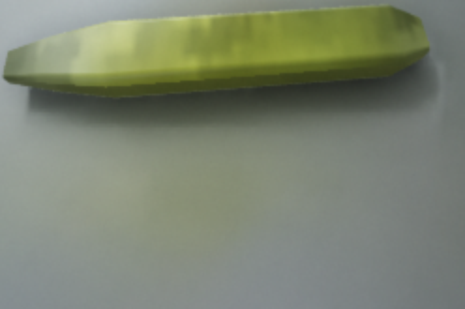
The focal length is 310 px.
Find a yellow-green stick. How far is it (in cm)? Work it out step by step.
Location: (184, 60)
Opposite edges: (4, 66), (427, 39)
Size in pixels = sqrt((427 - 4)^2 + (66 - 39)^2) = 424 px
Actual size ≈ 12.1 cm
Distance from the camera = focal length * actual size / size in pixels = 310 * 12.1 / 424 = 8.8 cm
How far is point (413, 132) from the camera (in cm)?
8.6
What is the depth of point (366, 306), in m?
0.07
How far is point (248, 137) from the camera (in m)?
0.09
